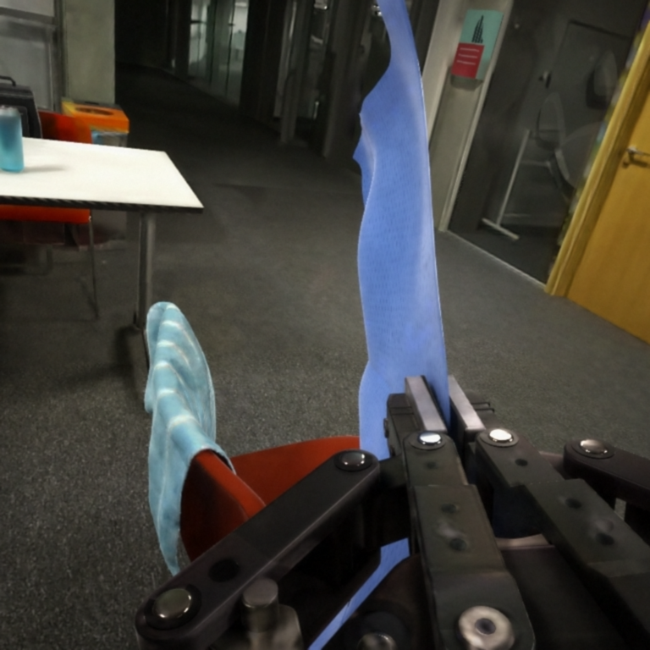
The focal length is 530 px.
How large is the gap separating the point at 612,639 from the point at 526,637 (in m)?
0.017

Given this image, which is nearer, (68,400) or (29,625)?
(29,625)

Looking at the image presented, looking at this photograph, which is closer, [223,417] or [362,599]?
[362,599]

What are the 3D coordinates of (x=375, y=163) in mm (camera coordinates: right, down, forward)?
(25, -80, 262)

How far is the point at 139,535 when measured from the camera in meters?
1.359

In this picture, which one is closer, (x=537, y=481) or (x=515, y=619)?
(x=515, y=619)

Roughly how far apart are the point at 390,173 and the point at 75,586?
4.337 feet

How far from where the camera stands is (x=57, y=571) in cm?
123.2

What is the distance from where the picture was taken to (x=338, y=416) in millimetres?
1971

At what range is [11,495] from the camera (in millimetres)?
1399

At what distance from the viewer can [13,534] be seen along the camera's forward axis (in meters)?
1.298

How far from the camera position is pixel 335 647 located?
2.85 inches

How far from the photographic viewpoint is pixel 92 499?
1.434m

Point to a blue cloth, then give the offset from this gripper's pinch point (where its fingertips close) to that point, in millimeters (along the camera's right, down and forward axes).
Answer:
[398,286], offset (-1, -42, 62)

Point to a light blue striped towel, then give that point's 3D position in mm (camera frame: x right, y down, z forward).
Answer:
[190, 390], at (-188, 92, 738)

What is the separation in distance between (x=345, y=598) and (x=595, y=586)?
53 mm

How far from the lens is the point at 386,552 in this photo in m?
0.172

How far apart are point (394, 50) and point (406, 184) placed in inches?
2.03

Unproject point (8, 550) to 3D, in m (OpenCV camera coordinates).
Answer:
(-0.754, 0.538, 1.258)
